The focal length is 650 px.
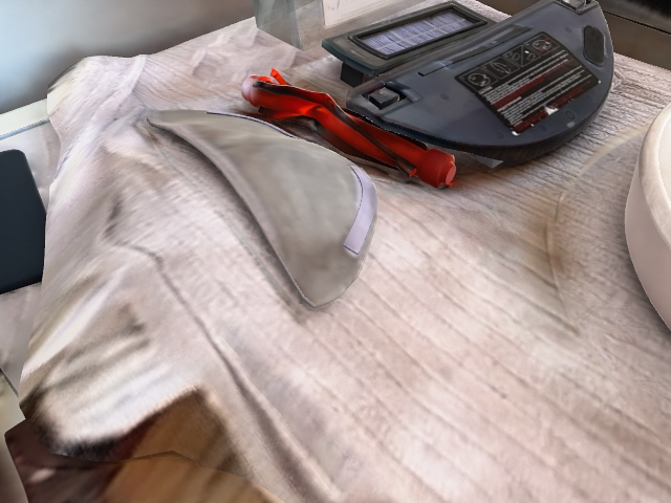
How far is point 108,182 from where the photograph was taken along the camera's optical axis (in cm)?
40.5

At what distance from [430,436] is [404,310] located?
0.079 meters

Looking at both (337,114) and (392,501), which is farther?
(337,114)

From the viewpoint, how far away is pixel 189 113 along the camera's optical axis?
1.688 ft

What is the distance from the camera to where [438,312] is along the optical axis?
0.366m

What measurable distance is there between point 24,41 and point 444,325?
0.486 metres

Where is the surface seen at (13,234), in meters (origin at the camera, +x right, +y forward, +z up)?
(-0.209, 0.423, 0.011)

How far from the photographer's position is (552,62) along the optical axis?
0.535m

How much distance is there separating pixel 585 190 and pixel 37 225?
379mm

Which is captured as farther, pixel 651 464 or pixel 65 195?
pixel 65 195

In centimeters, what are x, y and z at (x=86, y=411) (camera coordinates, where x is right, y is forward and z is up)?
(-11.3, 29.8, -7.3)

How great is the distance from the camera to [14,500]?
29.8 centimetres

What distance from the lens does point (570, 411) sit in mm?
331

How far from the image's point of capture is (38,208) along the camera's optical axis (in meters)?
0.443

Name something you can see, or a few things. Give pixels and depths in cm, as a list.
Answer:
- robot vacuum water tank (543, 81): 52.0 cm

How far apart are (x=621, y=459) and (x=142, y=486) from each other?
0.222 metres

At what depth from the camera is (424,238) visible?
1.337 ft
